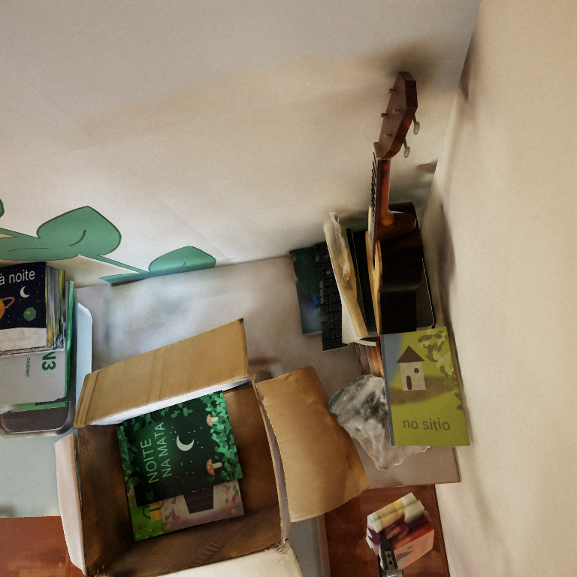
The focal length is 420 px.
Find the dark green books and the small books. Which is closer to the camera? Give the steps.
Dark green books: at (191, 448), depth ≈ 100.2 cm
Small books: at (398, 518), depth ≈ 72.4 cm
Compare the depths: 72.4 < 100.2
Answer: small books
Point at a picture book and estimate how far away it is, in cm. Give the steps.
Pixel: (203, 504)
Edges: (161, 514), (241, 497)
Size in pixels = √((241 − 161)² + (514 − 497)²) = 82 px
Actual size ≈ 20.0 cm
Distance from the camera = focal length × actual size / size in pixels = 420 × 20.0 / 82 = 102.4 cm
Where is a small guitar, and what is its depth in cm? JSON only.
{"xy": [396, 223], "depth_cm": 66.4}
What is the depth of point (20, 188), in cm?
65.7
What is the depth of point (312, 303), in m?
1.02
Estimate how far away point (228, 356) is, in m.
0.89
